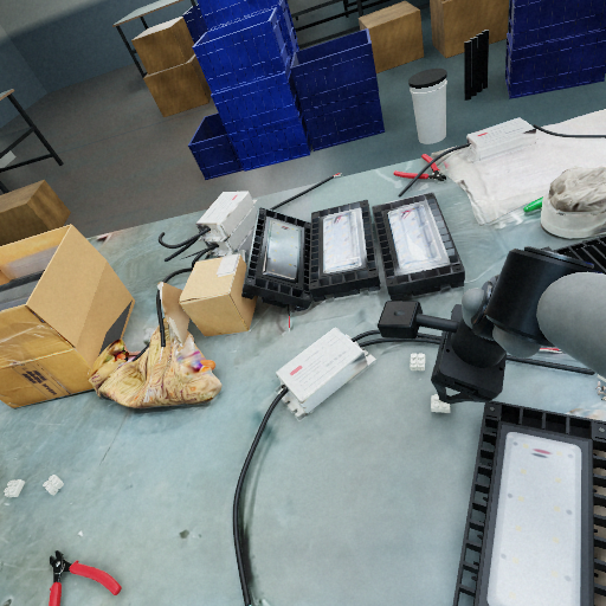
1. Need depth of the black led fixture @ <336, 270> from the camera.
768 mm.
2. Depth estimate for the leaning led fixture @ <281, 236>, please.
859 mm.
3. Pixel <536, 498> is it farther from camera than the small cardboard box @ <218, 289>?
No.
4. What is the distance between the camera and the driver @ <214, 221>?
881 mm.
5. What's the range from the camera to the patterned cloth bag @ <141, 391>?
722 mm.
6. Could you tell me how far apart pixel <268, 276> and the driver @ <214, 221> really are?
206 mm.
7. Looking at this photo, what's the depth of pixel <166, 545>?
550 mm.
